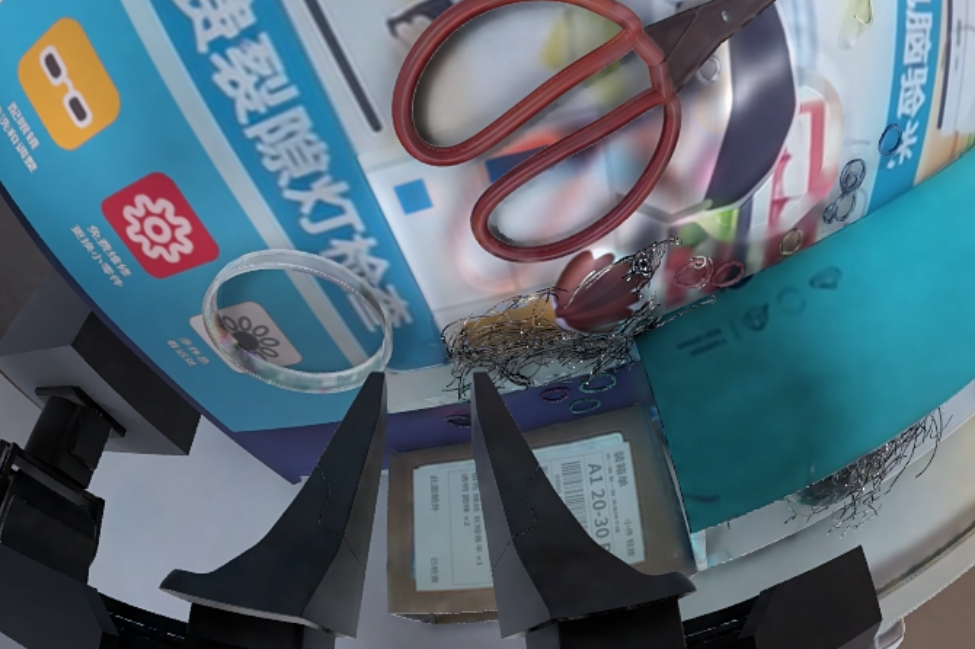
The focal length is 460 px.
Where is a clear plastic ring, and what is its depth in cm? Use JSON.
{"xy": [326, 306], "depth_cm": 19.4}
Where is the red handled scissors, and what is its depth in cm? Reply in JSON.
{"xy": [693, 40], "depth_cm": 11.6}
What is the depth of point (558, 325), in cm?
20.1
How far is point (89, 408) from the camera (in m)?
0.261
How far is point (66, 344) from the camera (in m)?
0.231
